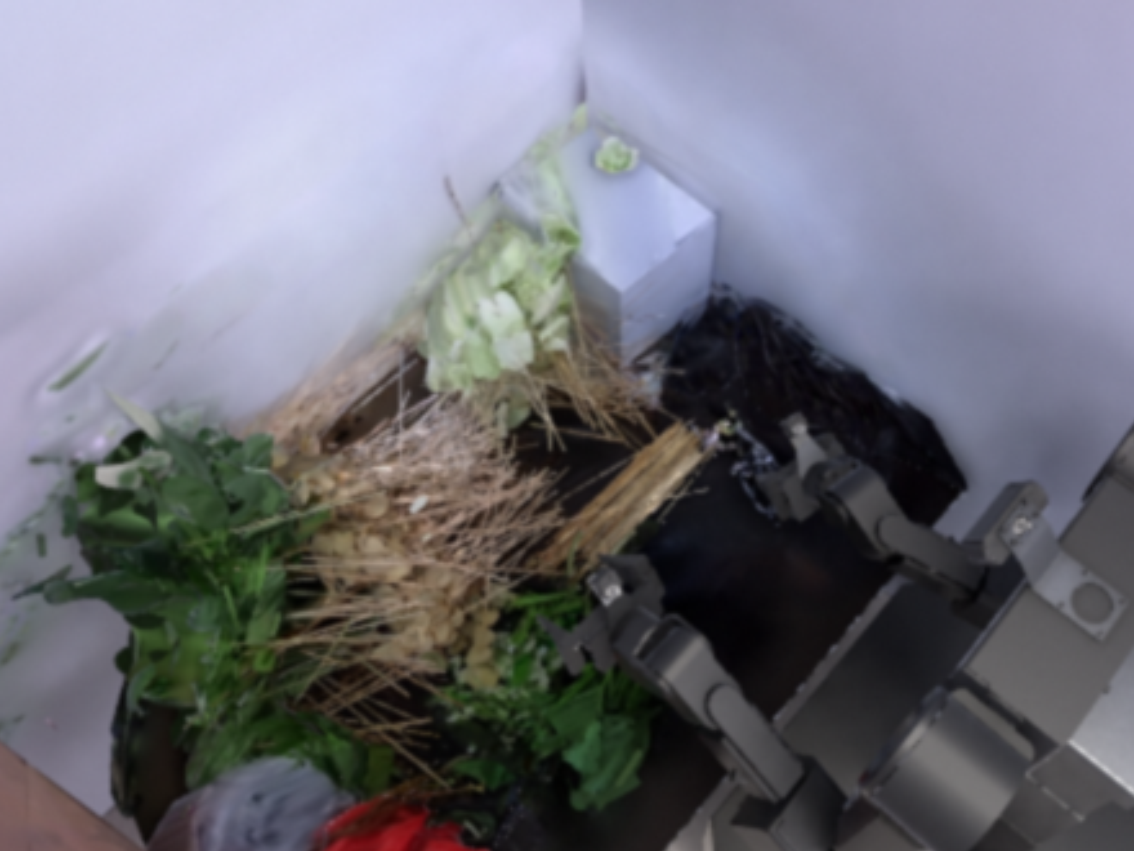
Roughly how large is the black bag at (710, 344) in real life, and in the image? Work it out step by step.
Real span: about 16.2 cm
Opposite edges: (694, 394), (727, 294)
Span in pixels = sqrt((727 - 694)^2 + (394 - 294)^2) = 105 px
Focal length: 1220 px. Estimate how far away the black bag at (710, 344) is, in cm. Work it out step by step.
Distance = focal length * real span / span in pixels = 1220 * 16.2 / 105 = 188.2 cm
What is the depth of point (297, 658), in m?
1.493
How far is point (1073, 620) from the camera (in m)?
1.130
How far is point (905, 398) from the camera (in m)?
1.740
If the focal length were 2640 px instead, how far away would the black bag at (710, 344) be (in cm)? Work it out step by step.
Distance = focal length * real span / span in pixels = 2640 * 16.2 / 105 = 407.3 cm
